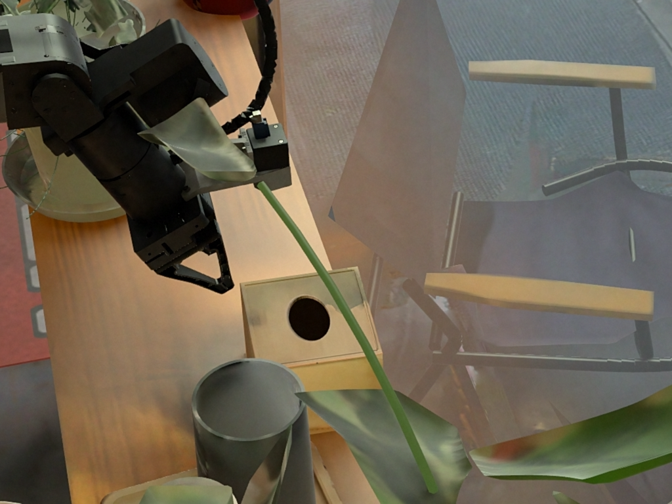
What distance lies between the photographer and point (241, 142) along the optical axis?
49.30 inches

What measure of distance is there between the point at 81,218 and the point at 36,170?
4.42 inches

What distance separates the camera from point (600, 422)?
0.92 metres

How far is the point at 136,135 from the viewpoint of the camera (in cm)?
120.8

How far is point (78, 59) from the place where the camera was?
114.6 centimetres

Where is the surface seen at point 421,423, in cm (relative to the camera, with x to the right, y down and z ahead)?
(5.4, 10.8, 98.4)

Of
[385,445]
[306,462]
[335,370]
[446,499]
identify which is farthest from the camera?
[335,370]

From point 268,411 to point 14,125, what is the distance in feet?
1.11

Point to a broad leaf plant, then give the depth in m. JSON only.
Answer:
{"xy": [390, 441], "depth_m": 0.956}

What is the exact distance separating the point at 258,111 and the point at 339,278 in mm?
272

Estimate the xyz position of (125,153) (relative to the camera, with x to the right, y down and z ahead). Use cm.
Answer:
(-16.2, -7.6, 120.4)

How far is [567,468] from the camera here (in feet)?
2.94

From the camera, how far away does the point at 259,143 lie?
1.25m

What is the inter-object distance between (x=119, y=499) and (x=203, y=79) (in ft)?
1.33

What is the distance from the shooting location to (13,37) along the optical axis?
1147 mm

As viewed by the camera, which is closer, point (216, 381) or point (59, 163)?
point (216, 381)

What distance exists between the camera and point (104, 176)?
47.93 inches

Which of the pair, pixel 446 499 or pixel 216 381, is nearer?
pixel 446 499
